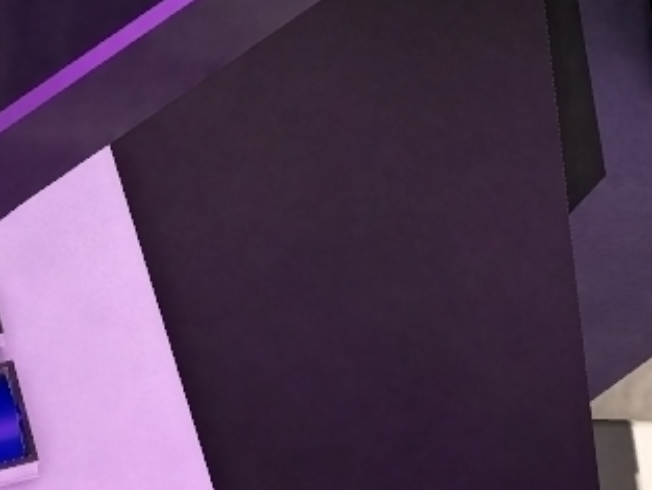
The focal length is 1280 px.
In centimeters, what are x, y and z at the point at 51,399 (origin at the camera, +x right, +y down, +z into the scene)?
(-10.4, 5.8, 47.8)

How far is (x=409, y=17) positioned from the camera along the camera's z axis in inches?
23.68

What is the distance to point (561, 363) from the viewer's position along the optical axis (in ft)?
1.785

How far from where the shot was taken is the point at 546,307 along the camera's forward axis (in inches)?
21.80

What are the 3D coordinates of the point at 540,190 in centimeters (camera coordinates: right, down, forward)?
(9.6, -2.4, 57.8)

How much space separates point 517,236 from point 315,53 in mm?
122

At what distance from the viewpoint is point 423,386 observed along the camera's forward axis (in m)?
0.524

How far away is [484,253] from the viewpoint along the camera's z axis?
21.95 inches

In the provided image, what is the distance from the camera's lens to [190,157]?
0.543 meters

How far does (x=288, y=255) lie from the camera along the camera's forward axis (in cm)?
53.5

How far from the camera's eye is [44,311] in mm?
492

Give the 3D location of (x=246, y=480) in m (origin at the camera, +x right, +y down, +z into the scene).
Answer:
(-0.031, 0.091, 0.490)

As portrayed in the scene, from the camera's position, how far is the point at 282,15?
9.38 inches

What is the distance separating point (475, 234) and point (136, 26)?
1.196 ft
